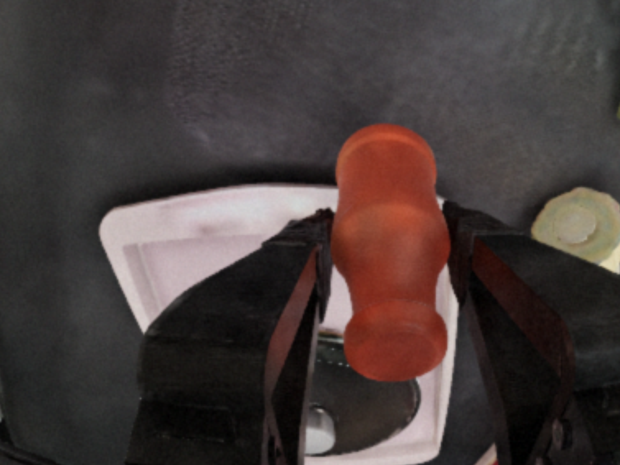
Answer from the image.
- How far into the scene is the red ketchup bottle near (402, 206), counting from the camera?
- 122 mm
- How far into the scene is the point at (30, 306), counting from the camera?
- 269 mm
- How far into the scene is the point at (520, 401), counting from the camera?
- 104 mm
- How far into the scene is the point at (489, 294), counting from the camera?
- 123 mm
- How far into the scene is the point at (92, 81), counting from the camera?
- 185 mm
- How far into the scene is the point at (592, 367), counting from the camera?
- 70 mm
